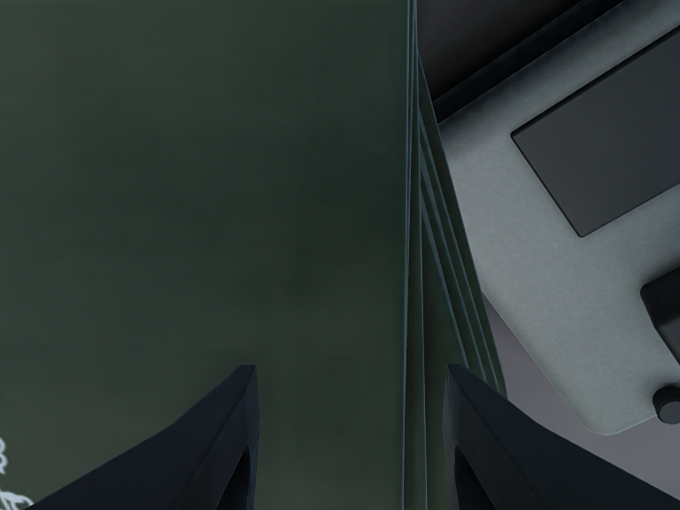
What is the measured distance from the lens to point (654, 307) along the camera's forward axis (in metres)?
0.881

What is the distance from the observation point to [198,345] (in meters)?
0.166

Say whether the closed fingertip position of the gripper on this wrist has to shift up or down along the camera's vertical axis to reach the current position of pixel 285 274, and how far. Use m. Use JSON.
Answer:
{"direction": "up", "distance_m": 0.021}

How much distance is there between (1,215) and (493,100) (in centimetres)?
77.4

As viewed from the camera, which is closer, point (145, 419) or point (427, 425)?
point (145, 419)

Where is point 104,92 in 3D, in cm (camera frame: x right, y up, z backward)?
(-4.2, 2.9, -14.3)

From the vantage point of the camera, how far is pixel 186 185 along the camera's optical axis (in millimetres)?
149

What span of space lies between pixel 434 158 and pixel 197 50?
0.102 meters

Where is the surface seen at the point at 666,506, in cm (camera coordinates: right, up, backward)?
(3.3, -2.5, -8.1)

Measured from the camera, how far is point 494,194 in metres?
0.902

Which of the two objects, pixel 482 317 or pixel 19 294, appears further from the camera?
pixel 482 317

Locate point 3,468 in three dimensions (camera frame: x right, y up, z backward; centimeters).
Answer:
(-7.9, -5.0, -18.9)

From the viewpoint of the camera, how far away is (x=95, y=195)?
6.00 inches

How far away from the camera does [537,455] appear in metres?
0.095

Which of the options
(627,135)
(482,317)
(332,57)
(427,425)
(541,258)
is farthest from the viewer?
(541,258)

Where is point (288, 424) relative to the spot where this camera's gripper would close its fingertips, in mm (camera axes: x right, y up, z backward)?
(-13, -12, -29)

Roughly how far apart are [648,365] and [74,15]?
0.956 metres

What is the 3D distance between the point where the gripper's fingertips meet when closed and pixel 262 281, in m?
0.029

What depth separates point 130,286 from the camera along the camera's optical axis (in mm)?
162

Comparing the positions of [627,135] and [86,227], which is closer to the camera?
[86,227]

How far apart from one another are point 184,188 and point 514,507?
85 millimetres

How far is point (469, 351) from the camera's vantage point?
207 millimetres

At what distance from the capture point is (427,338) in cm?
18.7

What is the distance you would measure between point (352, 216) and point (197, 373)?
49mm

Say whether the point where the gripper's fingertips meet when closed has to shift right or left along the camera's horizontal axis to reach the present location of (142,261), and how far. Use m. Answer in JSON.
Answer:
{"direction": "left", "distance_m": 0.041}

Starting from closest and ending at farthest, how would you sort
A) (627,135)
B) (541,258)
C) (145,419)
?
1. (145,419)
2. (627,135)
3. (541,258)

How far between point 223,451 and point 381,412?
0.216 ft
